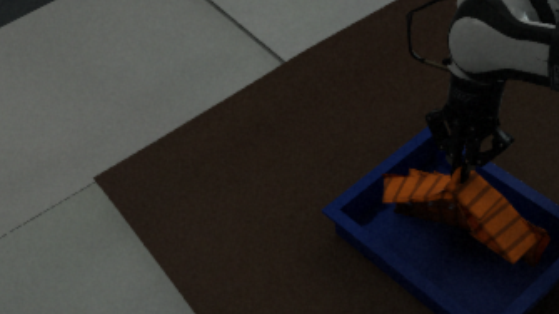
Say the depth of the point at (x=94, y=179). I need it in m.
About 1.55 m.
Out of the point at (x=209, y=286) and the point at (x=187, y=72), which one is the farther away?
The point at (x=187, y=72).
Tell me if the point at (x=171, y=86) is farther away than the point at (x=389, y=241). (Y/N)
Y.
camera to the point at (x=396, y=184) distance pls
I need it in m.
About 1.23 m.
So how far away from us is the point at (x=458, y=72) in this picture (m)?
About 1.03 m.
what's the real distance the point at (x=187, y=72) to the point at (x=171, y=86)
I need it in m.
About 0.05 m.
